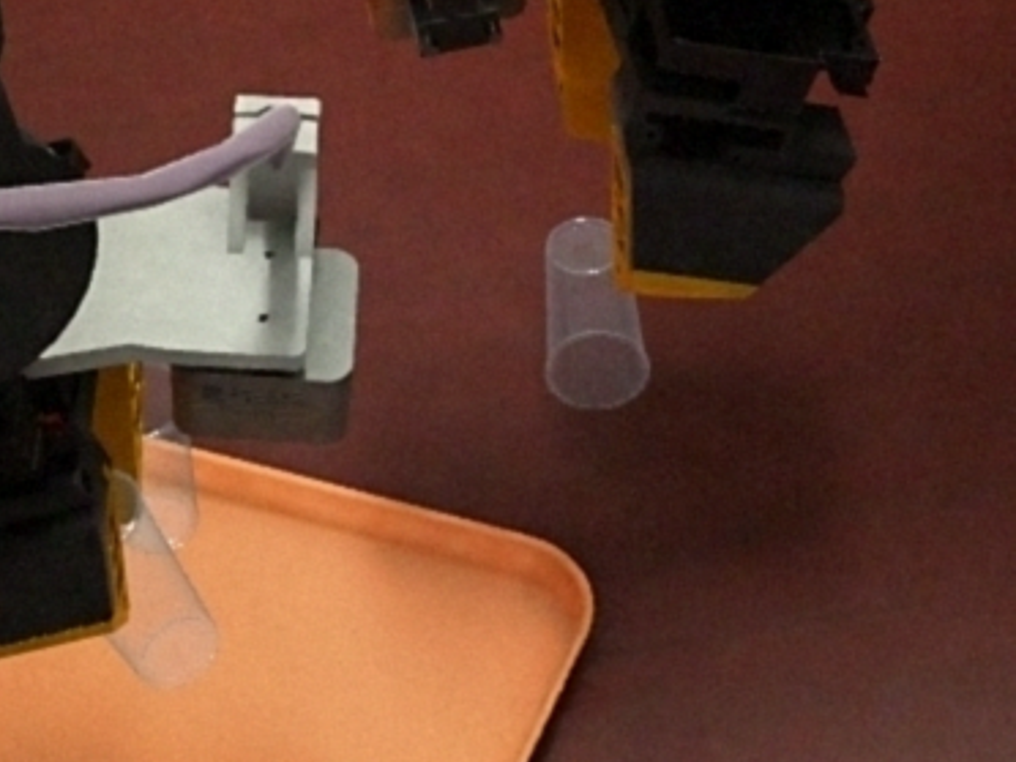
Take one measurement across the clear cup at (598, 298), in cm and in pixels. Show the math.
Real size ≈ 6.0 cm
Edge pixels: (598, 218), (598, 408)
Size in pixels = 408 - 218 = 190 px
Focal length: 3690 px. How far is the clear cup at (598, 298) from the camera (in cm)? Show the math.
Depth = focal length × real size / size in pixels = 3690 × 6.0 / 190 = 116.5 cm
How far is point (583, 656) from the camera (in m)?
1.042
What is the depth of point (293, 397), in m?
0.838
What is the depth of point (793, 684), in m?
1.024
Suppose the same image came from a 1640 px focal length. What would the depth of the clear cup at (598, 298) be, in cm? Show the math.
Depth = focal length × real size / size in pixels = 1640 × 6.0 / 190 = 51.8 cm
